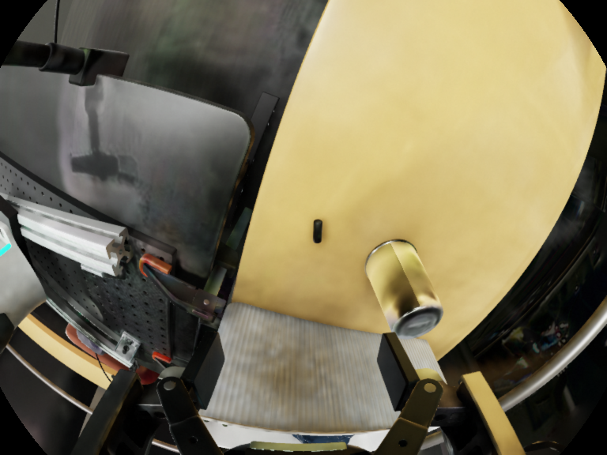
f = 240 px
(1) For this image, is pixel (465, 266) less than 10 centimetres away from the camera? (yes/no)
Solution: no
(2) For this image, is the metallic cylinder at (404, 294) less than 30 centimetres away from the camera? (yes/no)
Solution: yes
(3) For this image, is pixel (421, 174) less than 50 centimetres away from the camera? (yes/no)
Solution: yes
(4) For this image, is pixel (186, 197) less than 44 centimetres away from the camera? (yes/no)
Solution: yes
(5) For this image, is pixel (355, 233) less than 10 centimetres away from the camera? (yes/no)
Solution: no
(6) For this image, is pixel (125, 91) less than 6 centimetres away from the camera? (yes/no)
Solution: no
